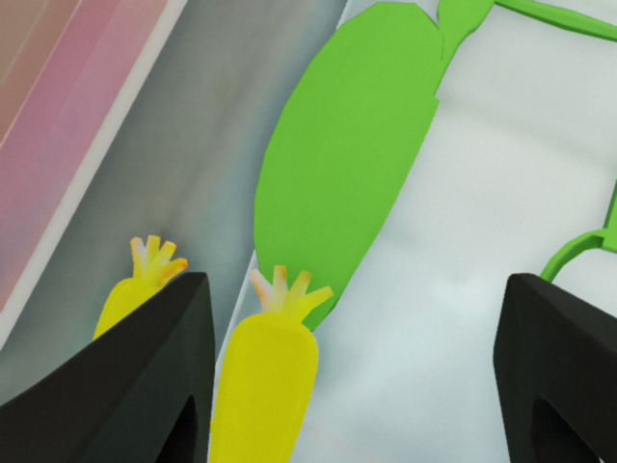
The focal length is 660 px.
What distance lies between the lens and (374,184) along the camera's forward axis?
9.2cm

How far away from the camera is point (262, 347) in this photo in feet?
0.30

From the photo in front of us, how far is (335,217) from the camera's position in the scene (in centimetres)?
9.2

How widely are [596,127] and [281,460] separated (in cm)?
6.3

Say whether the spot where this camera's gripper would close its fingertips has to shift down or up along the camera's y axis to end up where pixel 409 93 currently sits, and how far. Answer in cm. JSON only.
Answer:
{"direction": "up", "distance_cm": 3.0}

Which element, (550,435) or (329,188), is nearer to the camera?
(550,435)

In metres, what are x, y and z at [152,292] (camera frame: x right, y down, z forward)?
(-0.022, 0.009, 0.095)

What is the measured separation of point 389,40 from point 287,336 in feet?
0.14

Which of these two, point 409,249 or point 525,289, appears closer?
point 525,289

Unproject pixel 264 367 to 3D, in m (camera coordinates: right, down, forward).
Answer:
(-0.006, 0.019, 0.092)

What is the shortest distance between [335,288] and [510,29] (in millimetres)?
46

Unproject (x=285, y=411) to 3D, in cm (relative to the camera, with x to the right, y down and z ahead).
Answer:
(-0.3, 2.4, 9.0)

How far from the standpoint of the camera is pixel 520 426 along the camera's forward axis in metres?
0.07

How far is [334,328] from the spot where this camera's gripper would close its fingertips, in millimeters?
10

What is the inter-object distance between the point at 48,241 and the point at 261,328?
0.03m

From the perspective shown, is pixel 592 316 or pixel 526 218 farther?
pixel 526 218

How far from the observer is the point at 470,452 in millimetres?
90

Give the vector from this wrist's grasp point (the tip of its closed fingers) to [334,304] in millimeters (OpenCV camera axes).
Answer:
(-2, 0, 8)

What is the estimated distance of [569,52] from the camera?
0.10 meters

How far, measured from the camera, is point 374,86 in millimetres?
94

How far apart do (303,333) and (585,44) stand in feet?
0.19

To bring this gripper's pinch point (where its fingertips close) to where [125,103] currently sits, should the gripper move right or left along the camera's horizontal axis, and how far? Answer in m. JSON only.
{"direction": "left", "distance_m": 0.033}

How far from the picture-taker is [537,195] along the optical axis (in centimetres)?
9.3

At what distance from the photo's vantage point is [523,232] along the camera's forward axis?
0.304ft
